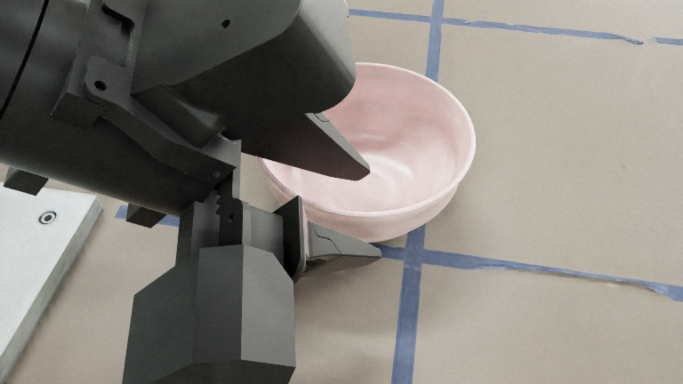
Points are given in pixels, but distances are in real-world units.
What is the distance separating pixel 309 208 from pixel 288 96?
0.375 ft

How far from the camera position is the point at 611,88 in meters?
0.399

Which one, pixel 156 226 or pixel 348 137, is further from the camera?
pixel 348 137

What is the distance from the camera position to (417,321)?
27.7cm

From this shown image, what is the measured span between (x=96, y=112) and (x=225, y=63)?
41 millimetres

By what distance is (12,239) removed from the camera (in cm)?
29.4

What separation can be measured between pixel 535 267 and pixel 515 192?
56 millimetres

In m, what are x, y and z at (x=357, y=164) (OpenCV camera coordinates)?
(0.008, -0.014, 0.258)

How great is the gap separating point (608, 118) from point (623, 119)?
1.1 cm

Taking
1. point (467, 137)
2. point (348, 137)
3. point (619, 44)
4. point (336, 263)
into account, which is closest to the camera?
point (336, 263)

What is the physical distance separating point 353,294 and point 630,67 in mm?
299

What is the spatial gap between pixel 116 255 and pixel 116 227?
21mm

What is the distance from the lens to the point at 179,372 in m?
0.141

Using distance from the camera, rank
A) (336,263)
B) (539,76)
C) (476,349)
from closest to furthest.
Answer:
(336,263), (476,349), (539,76)

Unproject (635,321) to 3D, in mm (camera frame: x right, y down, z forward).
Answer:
(154, 68, 277)

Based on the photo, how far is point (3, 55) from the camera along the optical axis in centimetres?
13.7

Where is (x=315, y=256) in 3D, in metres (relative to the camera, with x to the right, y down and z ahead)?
(-0.010, 0.024, 0.197)

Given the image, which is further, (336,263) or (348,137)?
(348,137)

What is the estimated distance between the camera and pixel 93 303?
0.284 meters

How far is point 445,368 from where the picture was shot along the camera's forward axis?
26.1 cm

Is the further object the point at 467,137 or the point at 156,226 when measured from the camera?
the point at 156,226

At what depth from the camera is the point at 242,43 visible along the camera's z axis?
0.134 metres

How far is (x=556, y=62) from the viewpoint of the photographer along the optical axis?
42.0cm
